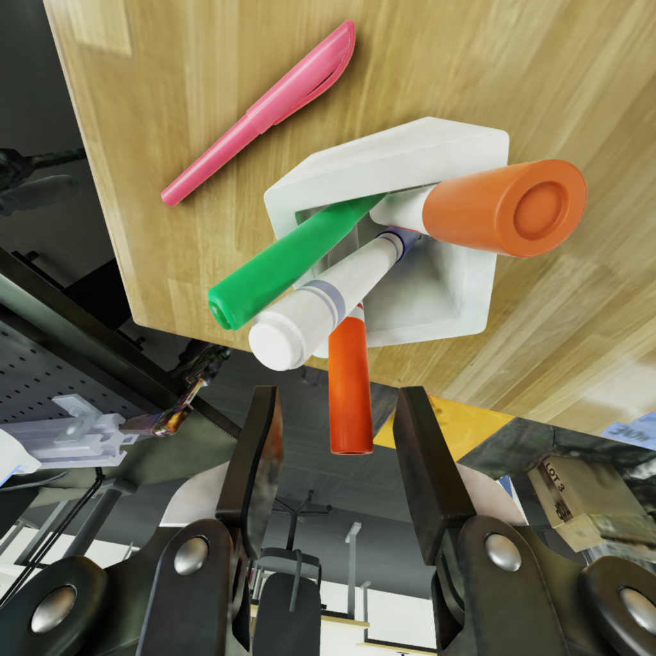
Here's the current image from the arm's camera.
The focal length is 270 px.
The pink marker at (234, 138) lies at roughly 5.7 inches from the camera.
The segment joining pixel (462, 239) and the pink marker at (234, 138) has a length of 5.7 inches.
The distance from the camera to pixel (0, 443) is 10.9 inches.
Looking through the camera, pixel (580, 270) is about 7.2 inches away.
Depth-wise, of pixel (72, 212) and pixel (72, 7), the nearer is pixel (72, 7).
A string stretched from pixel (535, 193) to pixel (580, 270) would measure 7.7 inches.
